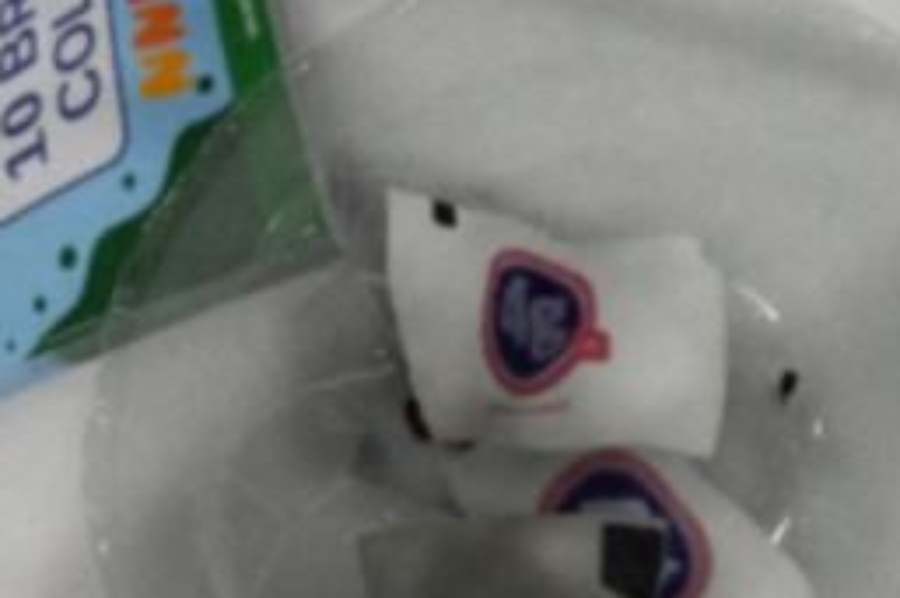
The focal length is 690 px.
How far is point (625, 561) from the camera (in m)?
0.071
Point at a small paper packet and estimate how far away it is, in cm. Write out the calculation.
Position in the image: (562, 312)
Opposite edges: (396, 314), (724, 341)
Apparent size = sqrt((724 - 396)^2 + (341 - 314)^2) = 329 px
True size ≈ 4.7 cm
Depth = focal length * true size / apparent size = 690 * 4.7 / 329 = 9.9 cm
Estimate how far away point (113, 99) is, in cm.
11.2
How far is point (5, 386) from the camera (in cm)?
11.9
